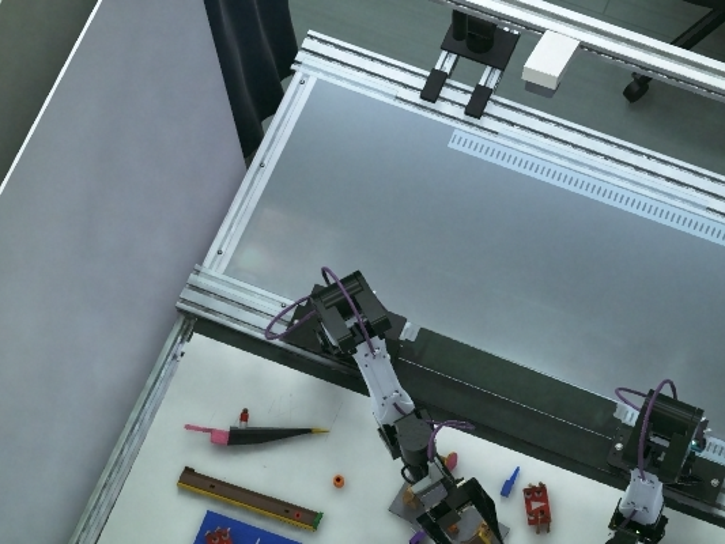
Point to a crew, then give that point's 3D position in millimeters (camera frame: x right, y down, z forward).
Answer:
(539, 494), at (305, 383, 3925)

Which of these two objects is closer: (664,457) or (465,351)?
(664,457)

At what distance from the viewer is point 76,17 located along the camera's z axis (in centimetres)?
354.8

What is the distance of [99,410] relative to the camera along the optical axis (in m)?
3.92

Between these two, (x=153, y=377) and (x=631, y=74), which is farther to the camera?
(x=631, y=74)

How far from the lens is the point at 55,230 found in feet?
11.13

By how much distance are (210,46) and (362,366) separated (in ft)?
1.95

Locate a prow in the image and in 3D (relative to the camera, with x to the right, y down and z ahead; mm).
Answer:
(265,433), at (-170, 283, 4001)

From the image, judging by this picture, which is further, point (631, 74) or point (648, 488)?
point (631, 74)

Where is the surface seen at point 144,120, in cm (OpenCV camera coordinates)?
(-34.4, -24.0, 360.5)

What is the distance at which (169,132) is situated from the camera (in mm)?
3745

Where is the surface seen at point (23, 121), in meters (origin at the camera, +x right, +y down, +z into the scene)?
(-0.519, -0.230, 3.493)

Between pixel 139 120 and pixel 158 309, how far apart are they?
1.817 feet

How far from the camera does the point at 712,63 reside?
3148 millimetres

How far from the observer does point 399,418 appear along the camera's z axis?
3.75 meters

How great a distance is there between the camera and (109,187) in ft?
11.67

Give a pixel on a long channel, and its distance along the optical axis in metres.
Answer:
(304, 521), 3.952 metres

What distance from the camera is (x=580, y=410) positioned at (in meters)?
4.01

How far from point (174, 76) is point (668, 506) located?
3.730ft

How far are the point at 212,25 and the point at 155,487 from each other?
2.676ft
